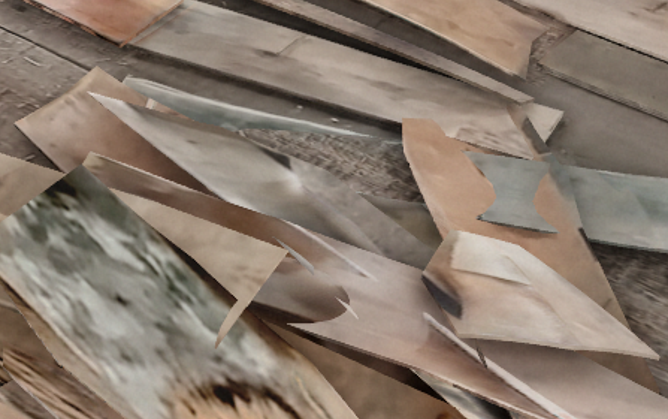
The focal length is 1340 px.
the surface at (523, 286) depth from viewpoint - 78 cm.
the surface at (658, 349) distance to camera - 81 cm.
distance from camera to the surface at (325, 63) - 102 cm.
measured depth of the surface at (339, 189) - 87 cm.
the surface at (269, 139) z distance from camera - 95 cm.
